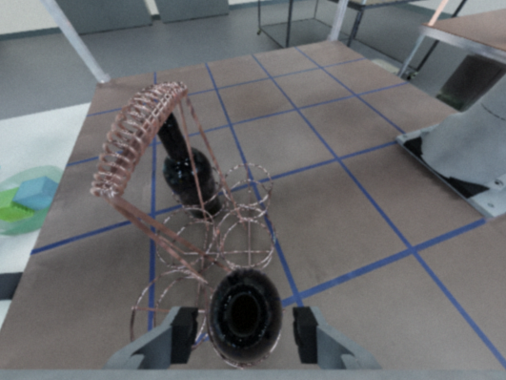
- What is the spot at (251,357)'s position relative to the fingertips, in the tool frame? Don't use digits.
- Zero centimetres right, six centimetres down and four centimetres forward.
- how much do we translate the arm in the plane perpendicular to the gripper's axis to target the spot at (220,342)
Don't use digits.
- Two centimetres left and five centimetres down.
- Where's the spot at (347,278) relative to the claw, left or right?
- Right.
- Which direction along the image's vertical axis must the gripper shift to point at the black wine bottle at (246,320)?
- Down.
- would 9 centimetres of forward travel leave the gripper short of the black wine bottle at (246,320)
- Yes.
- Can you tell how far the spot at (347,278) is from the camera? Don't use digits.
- Thirty-two centimetres.
